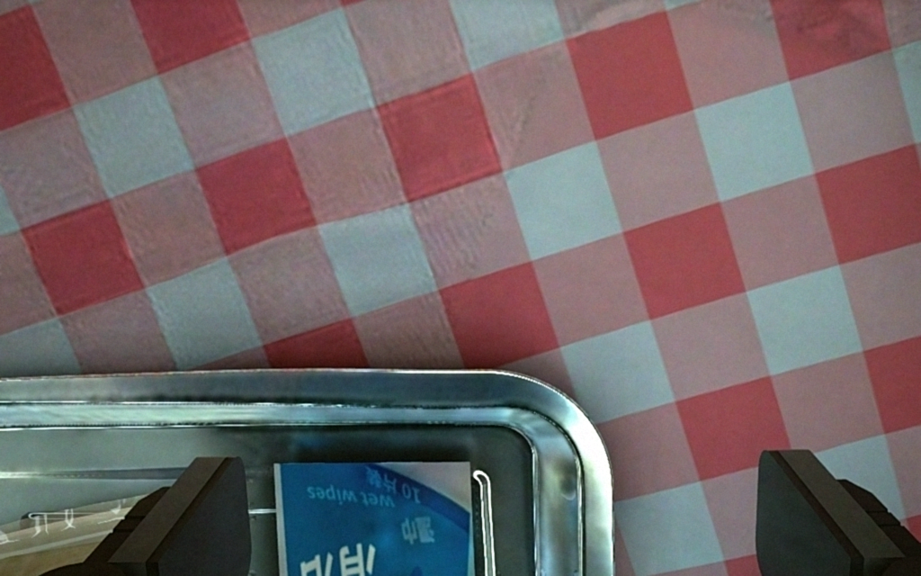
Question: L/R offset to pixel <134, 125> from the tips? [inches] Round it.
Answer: 4 inches to the left

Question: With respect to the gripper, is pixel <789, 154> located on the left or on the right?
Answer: right

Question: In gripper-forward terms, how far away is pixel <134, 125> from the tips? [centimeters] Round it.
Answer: around 13 centimeters

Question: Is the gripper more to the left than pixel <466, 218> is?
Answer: no

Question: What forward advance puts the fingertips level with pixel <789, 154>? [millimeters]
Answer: around 129 millimeters

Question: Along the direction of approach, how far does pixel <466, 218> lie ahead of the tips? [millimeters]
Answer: around 129 millimeters

